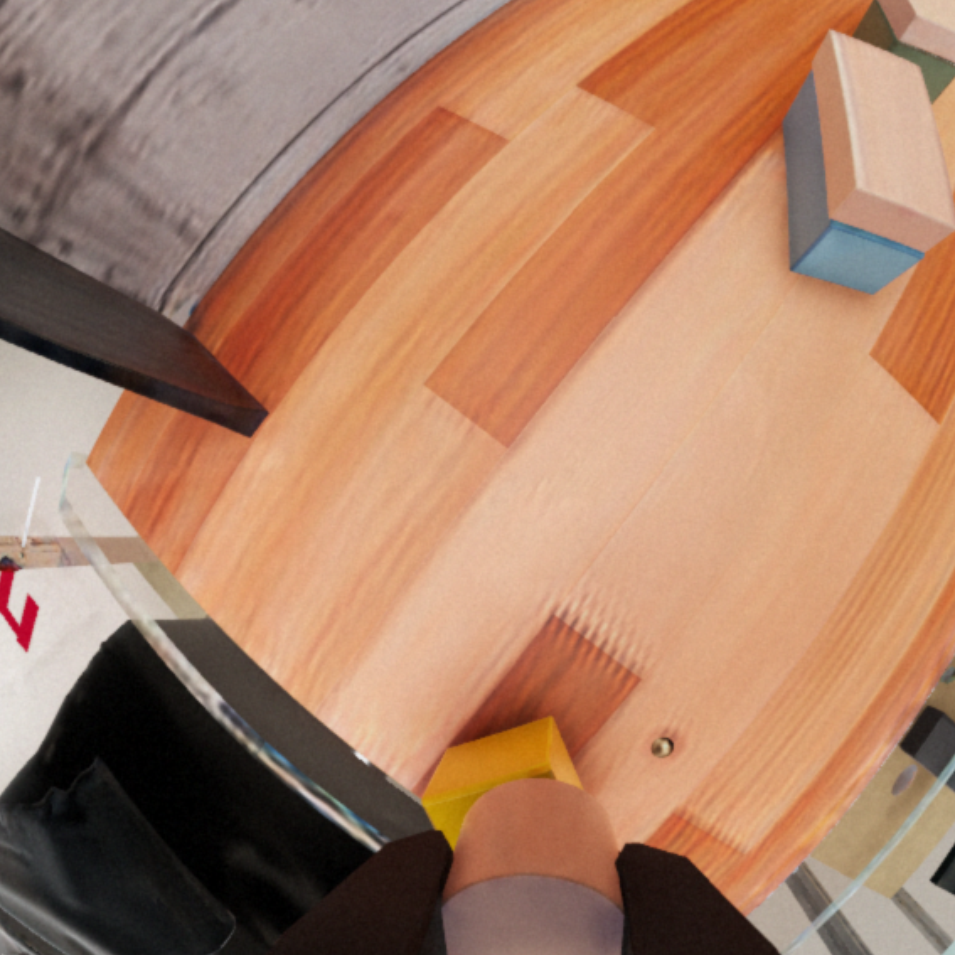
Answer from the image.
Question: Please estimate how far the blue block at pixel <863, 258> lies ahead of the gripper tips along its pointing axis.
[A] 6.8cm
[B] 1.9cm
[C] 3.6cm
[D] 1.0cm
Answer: C

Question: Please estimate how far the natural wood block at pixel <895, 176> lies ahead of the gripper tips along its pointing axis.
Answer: 1.0cm.

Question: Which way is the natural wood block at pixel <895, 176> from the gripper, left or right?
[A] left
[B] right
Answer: B

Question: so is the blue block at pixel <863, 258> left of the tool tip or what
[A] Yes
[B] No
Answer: B

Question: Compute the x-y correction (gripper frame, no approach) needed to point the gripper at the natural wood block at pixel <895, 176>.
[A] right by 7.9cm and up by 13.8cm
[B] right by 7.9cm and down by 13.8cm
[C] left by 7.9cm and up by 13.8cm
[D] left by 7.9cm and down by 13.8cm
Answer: A

